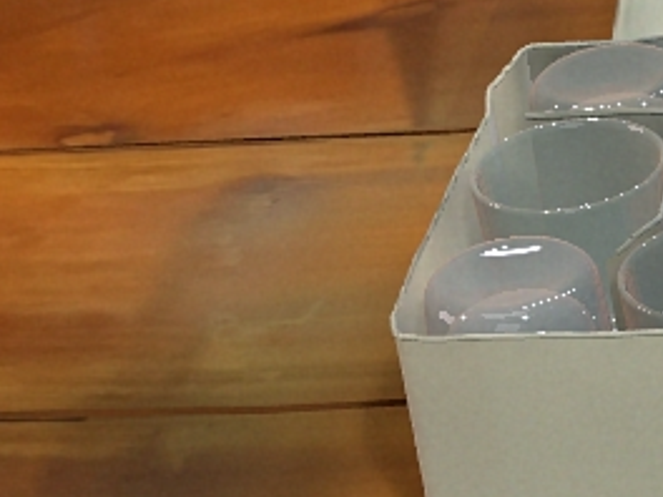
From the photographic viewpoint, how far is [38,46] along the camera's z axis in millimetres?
1251

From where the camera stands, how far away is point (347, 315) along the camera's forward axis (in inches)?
41.63

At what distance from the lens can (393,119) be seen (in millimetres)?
1159

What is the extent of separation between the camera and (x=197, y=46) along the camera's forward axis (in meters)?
1.229

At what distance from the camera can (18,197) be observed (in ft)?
3.794

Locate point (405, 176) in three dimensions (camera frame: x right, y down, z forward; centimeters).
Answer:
(2.1, -2.1, 112.4)

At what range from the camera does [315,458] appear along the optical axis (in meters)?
0.994

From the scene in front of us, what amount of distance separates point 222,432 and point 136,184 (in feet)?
0.510

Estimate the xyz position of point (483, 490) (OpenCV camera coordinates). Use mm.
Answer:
(36, 57, 921)

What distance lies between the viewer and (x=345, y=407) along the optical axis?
3.337 feet

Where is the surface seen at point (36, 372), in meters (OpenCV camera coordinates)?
(-0.080, 0.034, 1.059)

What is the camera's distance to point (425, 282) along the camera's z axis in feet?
3.100

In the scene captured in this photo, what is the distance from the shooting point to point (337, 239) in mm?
1097
